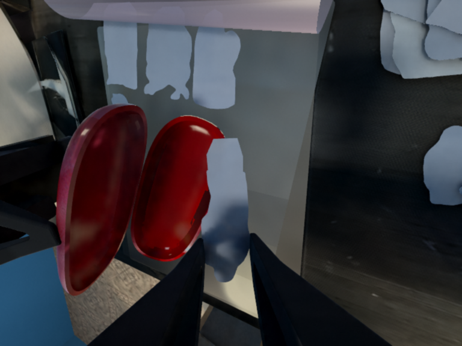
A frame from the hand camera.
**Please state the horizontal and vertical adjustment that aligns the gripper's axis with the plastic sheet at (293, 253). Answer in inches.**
In the gripper's own frame, pointing the fingers straight at the plastic sheet at (293, 253) calls for a shift of 2.4 in right and 2.2 in down.

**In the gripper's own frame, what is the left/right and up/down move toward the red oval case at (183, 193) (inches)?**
To center the red oval case at (183, 193) on the tool axis, the gripper moves 1.7 in left and 0.7 in down.

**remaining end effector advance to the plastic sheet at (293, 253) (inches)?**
I'd say 1.8 in.

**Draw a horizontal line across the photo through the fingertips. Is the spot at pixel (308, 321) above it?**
No.

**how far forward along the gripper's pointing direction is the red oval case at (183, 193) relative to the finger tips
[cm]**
About 8.9 cm.

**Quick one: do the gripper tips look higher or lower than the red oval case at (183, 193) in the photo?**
The gripper tips are lower in the photo.

